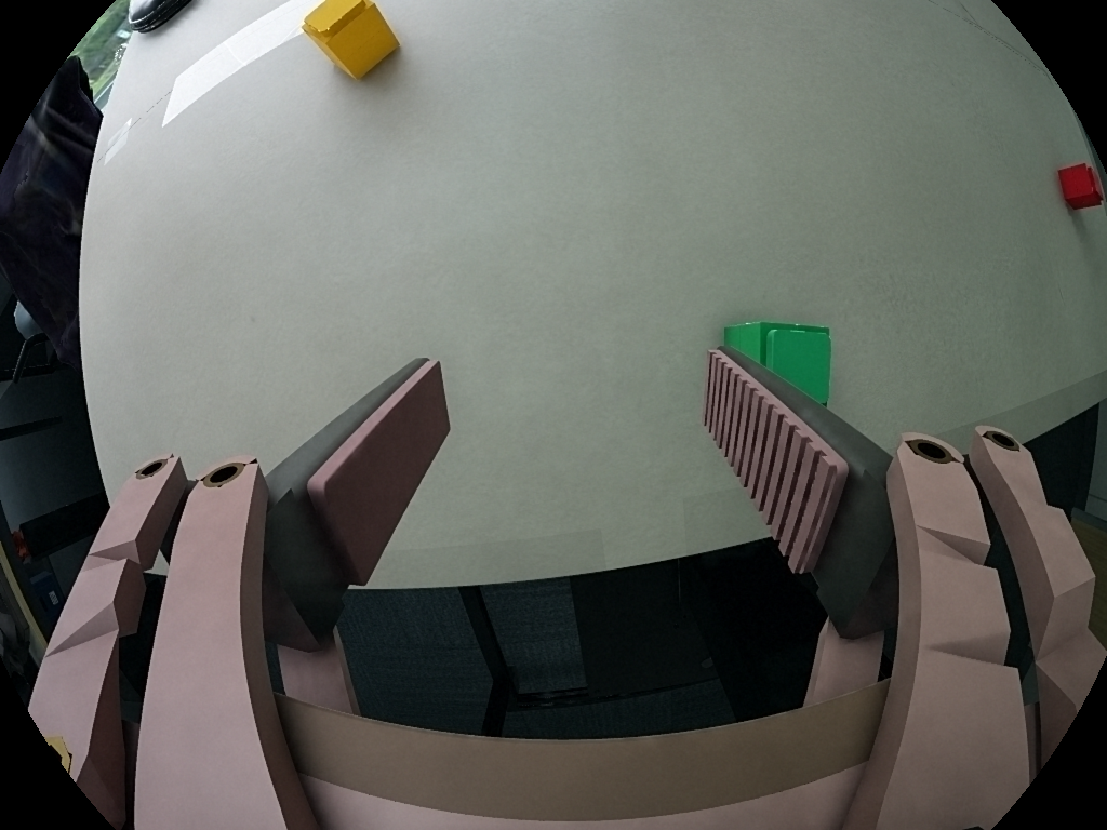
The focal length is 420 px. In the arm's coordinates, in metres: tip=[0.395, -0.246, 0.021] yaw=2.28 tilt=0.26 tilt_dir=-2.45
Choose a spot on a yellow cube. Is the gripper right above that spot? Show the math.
Yellow cube: pixel (360, 40)
Going straight down, the gripper lands at: (573, 369)
Offset right in the picture ≈ -0.098 m
Offset up in the picture ≈ 0.181 m
Picture right, in the arm's axes = (cos(yaw), sin(yaw)) = (cos(2.28), sin(2.28)) = (-0.651, 0.759)
Picture up, in the arm's axes = (-sin(yaw), cos(yaw)) = (-0.759, -0.651)
Move = offset right × picture right + offset up × picture up = -0.098 × (-0.651, 0.759) + 0.181 × (-0.759, -0.651) = (-0.074, -0.192) m
New position = tip + move = (0.395, -0.246) + (-0.074, -0.192) = (0.321, -0.438) m
Length of the move = √((-0.074)² + (-0.192)²) = 0.206 m
Lined up (within 0.02 m)? 0.206 ≥ 0.02, so no
